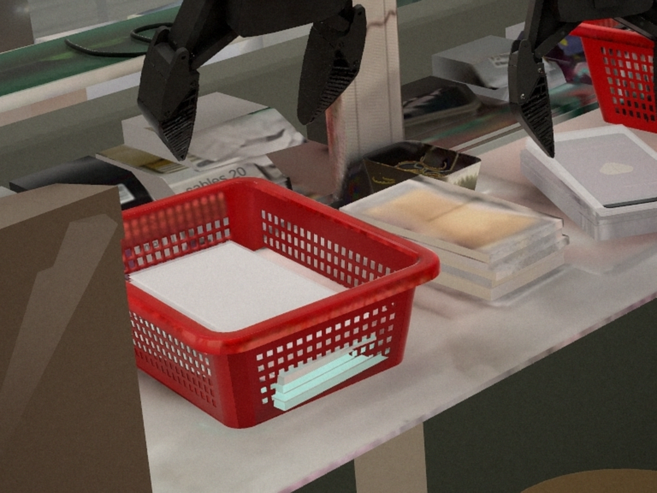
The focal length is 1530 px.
The z-distance from the camera to the red basket located at (232, 350) is 0.92 metres.
Between pixel (399, 224) and pixel (630, 490), the one that lies farther from the camera is pixel (630, 490).
Between the red basket located at (232, 350) and pixel (630, 490), the distance is 0.68 metres.
